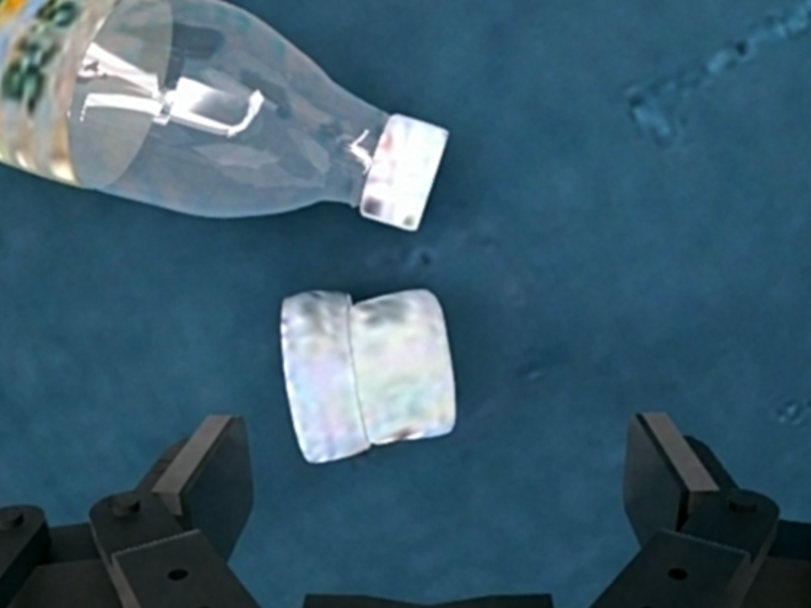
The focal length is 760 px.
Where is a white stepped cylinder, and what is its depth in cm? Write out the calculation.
Location: (403, 343)
Edge pixels: (391, 294), (413, 438)
Apparent size = √((413 - 391)² + (438 - 294)²) = 146 px
Actual size ≈ 4.6 cm
Distance = focal length × actual size / apparent size = 760 × 4.6 / 146 = 23.9 cm
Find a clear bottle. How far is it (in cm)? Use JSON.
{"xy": [112, 70], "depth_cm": 17.6}
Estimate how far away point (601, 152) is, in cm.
24.8
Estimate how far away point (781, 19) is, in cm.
22.9
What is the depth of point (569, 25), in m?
0.23
